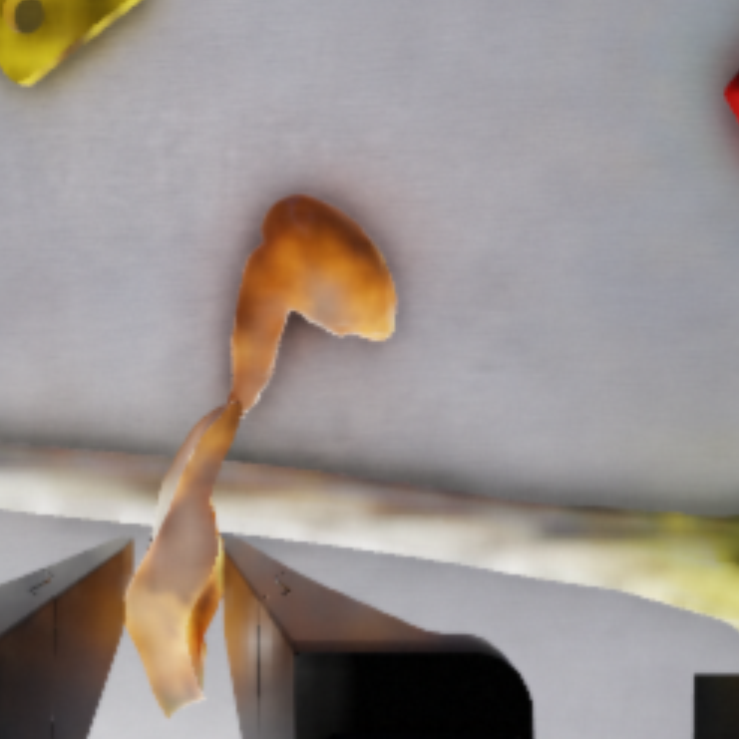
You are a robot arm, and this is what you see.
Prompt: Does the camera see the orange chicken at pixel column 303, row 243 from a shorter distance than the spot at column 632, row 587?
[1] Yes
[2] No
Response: 1

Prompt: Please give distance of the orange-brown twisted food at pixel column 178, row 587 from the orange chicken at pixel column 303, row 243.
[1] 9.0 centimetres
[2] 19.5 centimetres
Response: 1

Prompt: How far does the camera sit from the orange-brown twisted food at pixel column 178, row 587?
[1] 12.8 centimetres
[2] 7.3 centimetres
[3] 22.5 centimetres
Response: 1

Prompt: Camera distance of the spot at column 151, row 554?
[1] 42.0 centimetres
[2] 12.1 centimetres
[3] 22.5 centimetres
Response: 2

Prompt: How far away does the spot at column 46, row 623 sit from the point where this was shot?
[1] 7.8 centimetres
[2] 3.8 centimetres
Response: 1

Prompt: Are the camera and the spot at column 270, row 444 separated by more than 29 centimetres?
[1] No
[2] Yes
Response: 1

